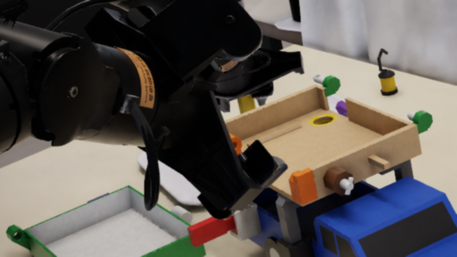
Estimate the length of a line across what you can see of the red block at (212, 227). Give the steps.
Actual span ≈ 4.5 cm
Edges: (189, 238), (232, 219)
Span in pixels = sqrt((232 - 189)^2 + (238 - 219)^2) = 47 px
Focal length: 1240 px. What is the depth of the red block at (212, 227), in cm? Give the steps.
Distance from the camera = focal length * actual span / span in pixels = 1240 * 4.5 / 47 = 118.7 cm
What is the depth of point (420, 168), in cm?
131.6
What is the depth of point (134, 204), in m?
1.360
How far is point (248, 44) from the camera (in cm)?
72.6
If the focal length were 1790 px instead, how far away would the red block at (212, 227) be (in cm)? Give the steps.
Distance from the camera = focal length * actual span / span in pixels = 1790 * 4.5 / 47 = 171.4 cm
